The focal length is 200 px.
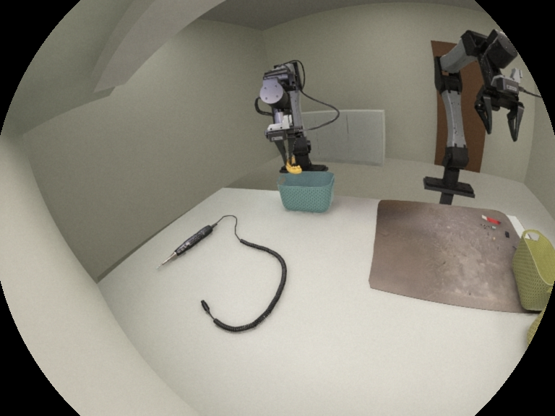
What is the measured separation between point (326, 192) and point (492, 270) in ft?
1.55

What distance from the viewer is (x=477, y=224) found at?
1.144 ft

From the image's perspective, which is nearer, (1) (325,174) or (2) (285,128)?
(2) (285,128)

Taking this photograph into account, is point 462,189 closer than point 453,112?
No

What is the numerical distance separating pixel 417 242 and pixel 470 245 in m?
0.15

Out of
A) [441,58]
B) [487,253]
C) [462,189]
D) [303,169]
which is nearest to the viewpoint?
[487,253]

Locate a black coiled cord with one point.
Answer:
(274, 298)

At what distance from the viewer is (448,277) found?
0.27m

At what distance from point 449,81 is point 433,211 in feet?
1.46

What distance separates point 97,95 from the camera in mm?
316

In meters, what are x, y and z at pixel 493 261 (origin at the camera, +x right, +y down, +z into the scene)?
(0.492, 0.122, 0.240)

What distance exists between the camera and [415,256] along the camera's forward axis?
1.120 ft

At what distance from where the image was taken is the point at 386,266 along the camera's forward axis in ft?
1.13

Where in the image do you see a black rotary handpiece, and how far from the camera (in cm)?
[195,238], 51.5 cm

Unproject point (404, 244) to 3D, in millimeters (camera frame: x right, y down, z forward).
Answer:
(288, 83, 380)

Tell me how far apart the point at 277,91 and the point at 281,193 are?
279 mm

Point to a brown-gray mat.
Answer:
[440,257]

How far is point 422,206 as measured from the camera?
0.48m

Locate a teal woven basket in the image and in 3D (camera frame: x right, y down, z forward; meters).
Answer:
(318, 195), at (0.108, -0.033, 0.513)

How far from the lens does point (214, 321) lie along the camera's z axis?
29.7 centimetres

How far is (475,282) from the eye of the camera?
23.1 cm
